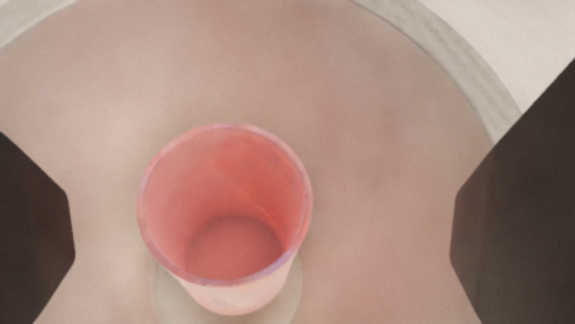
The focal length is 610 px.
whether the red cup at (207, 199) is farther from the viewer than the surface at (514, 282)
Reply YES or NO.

YES

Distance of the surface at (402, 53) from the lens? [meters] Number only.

0.170

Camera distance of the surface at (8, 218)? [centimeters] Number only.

7.5

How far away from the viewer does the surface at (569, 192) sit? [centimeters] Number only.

5.8

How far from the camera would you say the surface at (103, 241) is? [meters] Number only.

0.192

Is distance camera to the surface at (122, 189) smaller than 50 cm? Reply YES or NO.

YES

